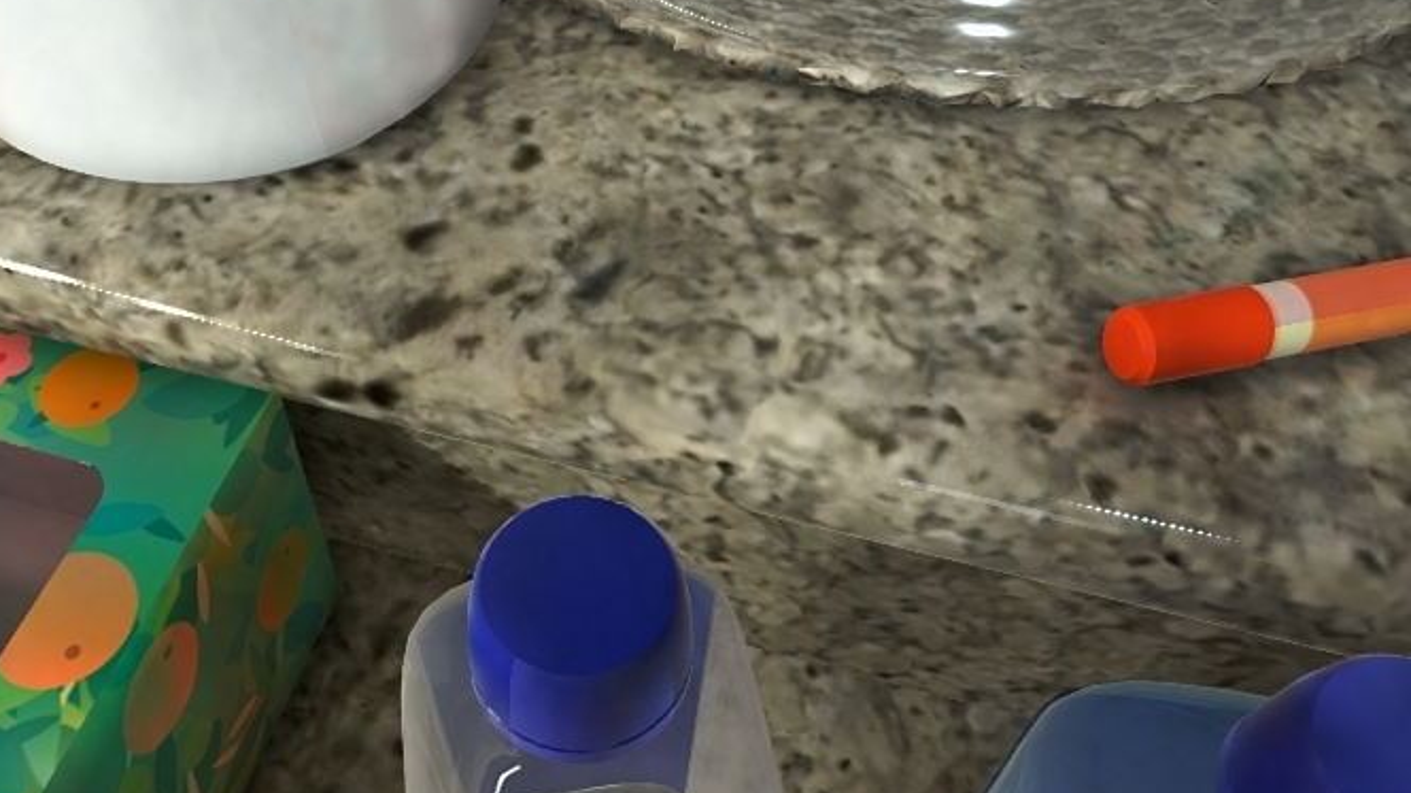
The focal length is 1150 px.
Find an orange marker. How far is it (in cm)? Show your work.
Pixel: (1382, 296)
Opposite edges: (1330, 272), (1343, 344)
Size in the image = sqrt((1343 - 1330)**2 + (344 - 272)**2) = 73 px
Actual size ~ 1.5 cm
Distance from the camera = focal length * actual size / size in the image = 1150 * 1.5 / 73 = 23.6 cm
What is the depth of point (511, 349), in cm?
24.7
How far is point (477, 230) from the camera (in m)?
0.267
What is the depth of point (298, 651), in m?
0.320
